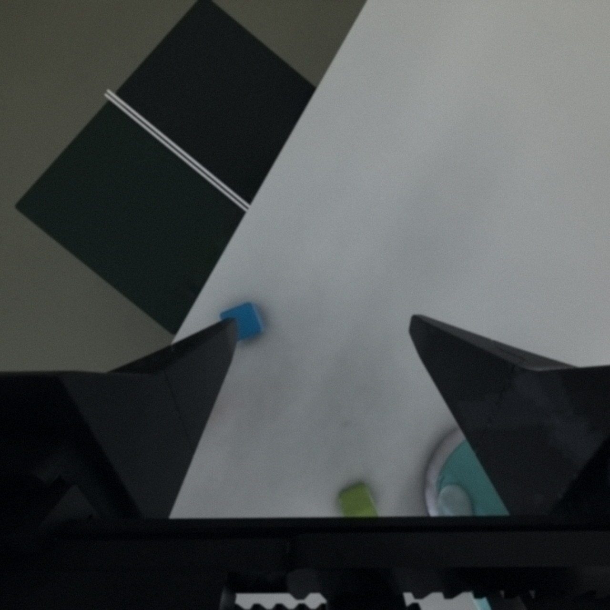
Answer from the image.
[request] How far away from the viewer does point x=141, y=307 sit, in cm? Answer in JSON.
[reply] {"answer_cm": 50.2}
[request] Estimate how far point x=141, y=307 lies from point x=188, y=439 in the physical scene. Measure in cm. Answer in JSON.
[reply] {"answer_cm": 54.0}
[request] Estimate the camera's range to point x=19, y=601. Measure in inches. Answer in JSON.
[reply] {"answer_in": 1.3}
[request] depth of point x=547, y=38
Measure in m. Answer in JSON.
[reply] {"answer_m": 0.214}
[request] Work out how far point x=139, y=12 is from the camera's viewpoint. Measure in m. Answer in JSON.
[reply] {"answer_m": 0.941}
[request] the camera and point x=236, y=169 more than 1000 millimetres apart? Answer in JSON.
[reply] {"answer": false}
